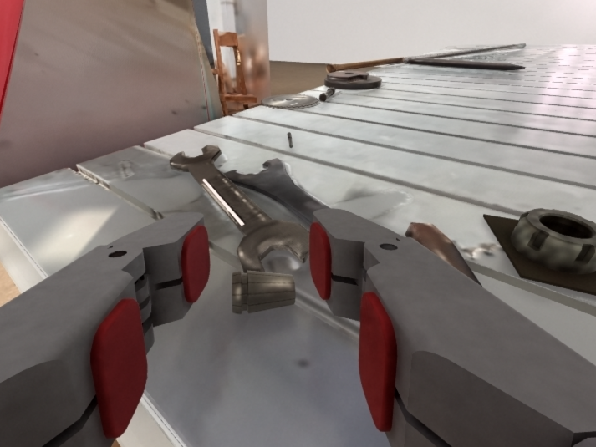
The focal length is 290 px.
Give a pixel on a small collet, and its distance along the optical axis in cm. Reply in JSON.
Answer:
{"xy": [249, 297], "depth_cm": 15.2}

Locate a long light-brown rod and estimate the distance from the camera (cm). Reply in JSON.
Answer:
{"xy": [328, 67], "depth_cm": 90.3}

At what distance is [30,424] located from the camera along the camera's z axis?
0.173ft

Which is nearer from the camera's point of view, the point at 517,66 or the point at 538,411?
the point at 538,411

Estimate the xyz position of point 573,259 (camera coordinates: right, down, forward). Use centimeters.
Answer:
(15.7, 1.8, 19.1)

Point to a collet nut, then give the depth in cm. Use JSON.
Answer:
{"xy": [574, 249], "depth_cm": 18.7}

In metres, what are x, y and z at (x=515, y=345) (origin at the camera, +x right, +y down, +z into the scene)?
(0.039, 0.022, 0.062)

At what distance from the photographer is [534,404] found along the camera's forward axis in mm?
50

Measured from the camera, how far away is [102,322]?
67 mm

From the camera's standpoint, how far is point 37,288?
2.94 inches

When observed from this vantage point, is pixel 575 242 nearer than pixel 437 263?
No

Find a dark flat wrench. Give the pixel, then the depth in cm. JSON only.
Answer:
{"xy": [299, 200], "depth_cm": 25.4}

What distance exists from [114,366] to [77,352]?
1.3 centimetres

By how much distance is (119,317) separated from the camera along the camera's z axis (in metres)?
0.072

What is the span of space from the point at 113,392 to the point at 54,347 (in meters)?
0.021

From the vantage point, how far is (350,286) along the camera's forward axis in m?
0.122

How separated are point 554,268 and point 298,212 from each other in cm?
16.4

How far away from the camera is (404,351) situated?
6.7 centimetres

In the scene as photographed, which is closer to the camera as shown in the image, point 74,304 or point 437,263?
point 74,304

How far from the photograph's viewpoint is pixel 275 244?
199 mm

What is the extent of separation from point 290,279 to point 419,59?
111.9cm

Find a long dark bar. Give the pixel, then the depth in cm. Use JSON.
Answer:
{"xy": [418, 62], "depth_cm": 101.0}

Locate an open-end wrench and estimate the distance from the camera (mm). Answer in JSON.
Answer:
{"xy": [221, 193], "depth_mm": 253}
